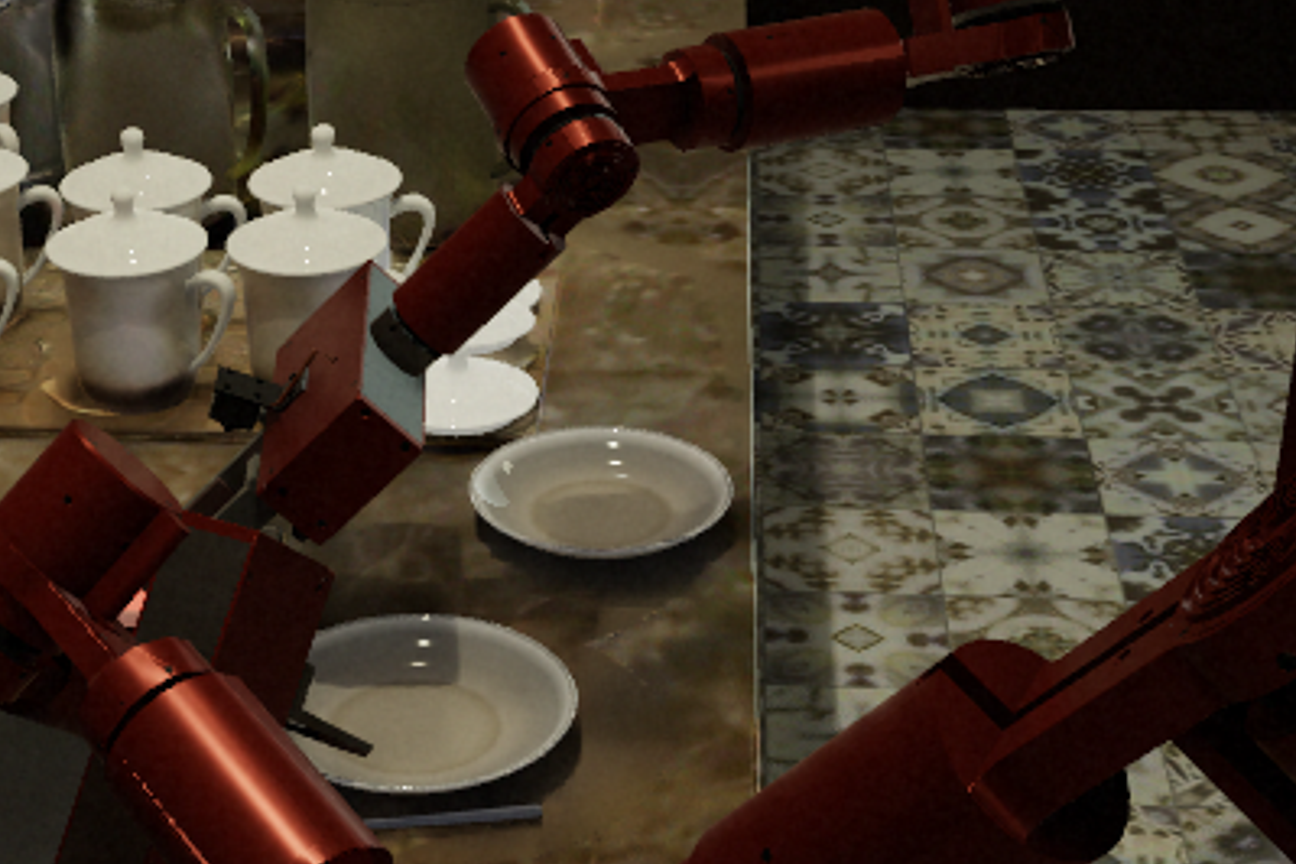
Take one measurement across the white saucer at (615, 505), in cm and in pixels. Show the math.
True size ≈ 14.7 cm
Edges: (470, 492), (734, 492)
Apparent size = 734 − 470 = 264 px
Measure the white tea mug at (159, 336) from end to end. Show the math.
True size ≈ 9.3 cm
Edges: (72, 345), (224, 330)
Apparent size = √((224 − 72)² + (345 − 330)²) = 153 px
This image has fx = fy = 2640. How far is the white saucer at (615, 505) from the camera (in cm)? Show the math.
Depth = focal length × true size ÷ apparent size = 2640 × 14.7 ÷ 264 = 147.0 cm
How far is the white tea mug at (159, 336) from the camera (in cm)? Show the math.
Depth = focal length × true size ÷ apparent size = 2640 × 9.3 ÷ 153 = 160.5 cm
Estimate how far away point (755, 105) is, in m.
1.290
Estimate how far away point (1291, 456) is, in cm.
86.2
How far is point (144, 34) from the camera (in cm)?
177.2
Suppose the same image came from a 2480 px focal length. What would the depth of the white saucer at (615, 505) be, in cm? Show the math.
Depth = focal length × true size ÷ apparent size = 2480 × 14.7 ÷ 264 = 138.1 cm
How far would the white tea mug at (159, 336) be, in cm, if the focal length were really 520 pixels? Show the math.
Depth = focal length × true size ÷ apparent size = 520 × 9.3 ÷ 153 = 31.6 cm
